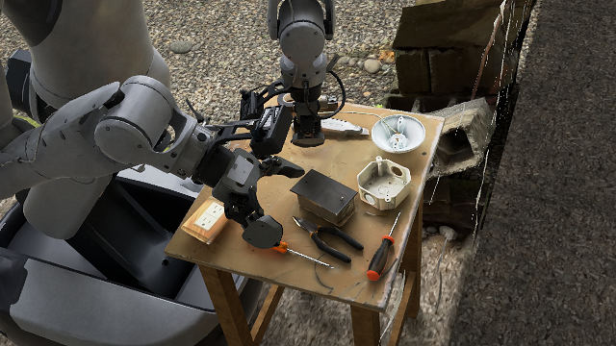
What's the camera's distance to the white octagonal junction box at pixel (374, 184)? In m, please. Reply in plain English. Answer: The camera sees the white octagonal junction box at pixel (374, 184) at a depth of 1.28 meters.
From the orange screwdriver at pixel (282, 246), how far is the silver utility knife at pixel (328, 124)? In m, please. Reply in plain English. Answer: The distance from the orange screwdriver at pixel (282, 246) to the silver utility knife at pixel (328, 124) is 0.33 meters.
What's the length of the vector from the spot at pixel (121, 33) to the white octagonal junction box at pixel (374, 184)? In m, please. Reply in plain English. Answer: The white octagonal junction box at pixel (374, 184) lies at a distance from the spot at pixel (121, 33) of about 0.54 meters.
